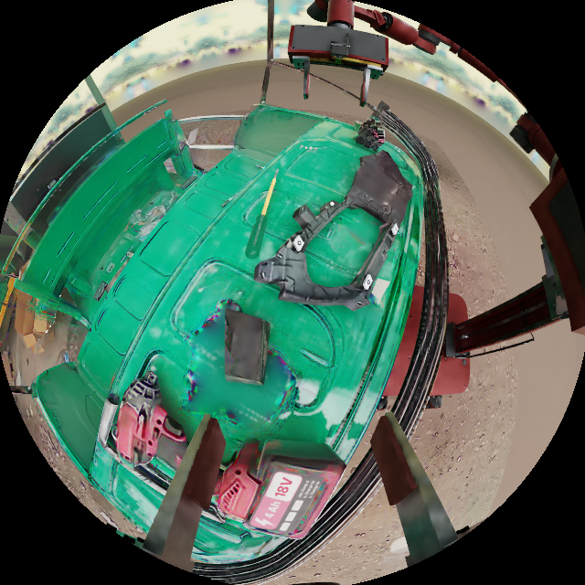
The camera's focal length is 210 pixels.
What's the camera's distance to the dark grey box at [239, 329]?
Approx. 23 cm
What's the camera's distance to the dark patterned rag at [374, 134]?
Approx. 42 cm
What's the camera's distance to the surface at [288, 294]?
Approx. 25 cm
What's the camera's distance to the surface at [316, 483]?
Approx. 13 cm
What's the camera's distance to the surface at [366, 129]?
Approx. 44 cm
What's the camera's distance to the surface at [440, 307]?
Approx. 27 cm
